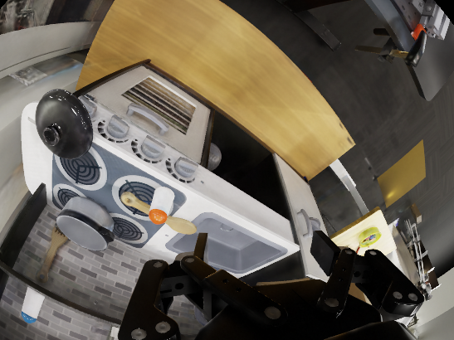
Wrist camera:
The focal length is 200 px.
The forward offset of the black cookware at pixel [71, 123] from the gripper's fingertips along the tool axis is 0.064 m.
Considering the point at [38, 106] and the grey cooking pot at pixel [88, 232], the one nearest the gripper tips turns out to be the point at [38, 106].
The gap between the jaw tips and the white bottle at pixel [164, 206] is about 0.167 m.
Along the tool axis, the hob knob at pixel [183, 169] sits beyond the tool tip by 0.185 m.
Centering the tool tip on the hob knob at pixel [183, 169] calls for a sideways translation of 0.099 m to the left.
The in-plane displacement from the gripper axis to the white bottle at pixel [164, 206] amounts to 0.117 m to the left and 0.013 m down.
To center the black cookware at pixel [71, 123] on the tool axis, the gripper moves 0.233 m to the left and 0.118 m up.
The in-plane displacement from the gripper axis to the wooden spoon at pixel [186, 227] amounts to 0.100 m to the left and 0.077 m down.
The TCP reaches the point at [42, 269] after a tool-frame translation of 0.411 m to the left, 0.149 m down and 0.074 m forward.
